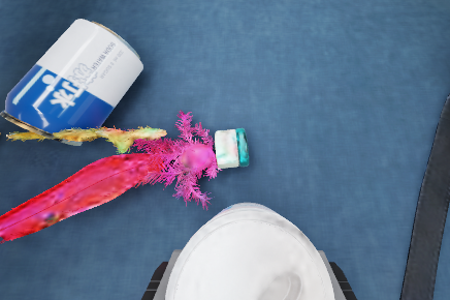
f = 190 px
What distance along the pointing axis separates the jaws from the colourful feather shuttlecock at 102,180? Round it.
About 2 inches.

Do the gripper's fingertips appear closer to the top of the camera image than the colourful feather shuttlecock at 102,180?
No.

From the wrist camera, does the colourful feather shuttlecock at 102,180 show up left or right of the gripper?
Left.

